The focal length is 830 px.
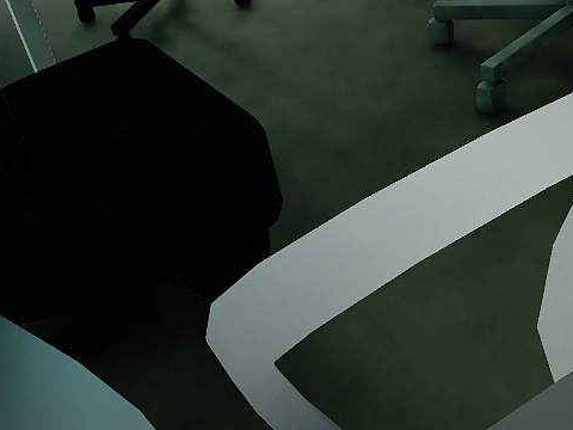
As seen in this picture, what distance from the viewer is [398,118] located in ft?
5.260

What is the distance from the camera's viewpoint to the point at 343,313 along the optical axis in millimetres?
1176

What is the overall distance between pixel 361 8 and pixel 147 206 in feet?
4.050

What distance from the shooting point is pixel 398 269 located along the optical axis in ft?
1.139

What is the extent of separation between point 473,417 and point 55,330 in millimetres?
657

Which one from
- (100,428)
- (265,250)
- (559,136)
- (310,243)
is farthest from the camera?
(265,250)

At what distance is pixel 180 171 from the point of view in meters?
1.066

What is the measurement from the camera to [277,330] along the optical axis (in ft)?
1.077

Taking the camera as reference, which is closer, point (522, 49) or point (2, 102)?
point (2, 102)

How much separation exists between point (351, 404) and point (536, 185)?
707 mm

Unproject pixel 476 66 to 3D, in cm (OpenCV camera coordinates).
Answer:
(39.0, -30.4, 171.3)

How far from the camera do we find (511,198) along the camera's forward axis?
36.7 cm

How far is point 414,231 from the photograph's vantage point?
1.140 feet

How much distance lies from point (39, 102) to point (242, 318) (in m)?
1.111

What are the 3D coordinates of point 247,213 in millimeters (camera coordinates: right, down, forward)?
(-53, -2, 1128)

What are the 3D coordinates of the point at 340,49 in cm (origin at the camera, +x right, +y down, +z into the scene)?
(12.6, -38.3, 193.2)

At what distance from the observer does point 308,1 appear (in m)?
2.239

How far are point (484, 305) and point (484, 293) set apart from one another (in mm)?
25

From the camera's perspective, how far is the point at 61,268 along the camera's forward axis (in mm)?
1057

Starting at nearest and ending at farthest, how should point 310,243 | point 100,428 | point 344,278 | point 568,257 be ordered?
point 100,428
point 344,278
point 310,243
point 568,257

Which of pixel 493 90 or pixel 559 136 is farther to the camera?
pixel 493 90

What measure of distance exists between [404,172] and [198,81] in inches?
15.64

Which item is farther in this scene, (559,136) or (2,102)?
(2,102)
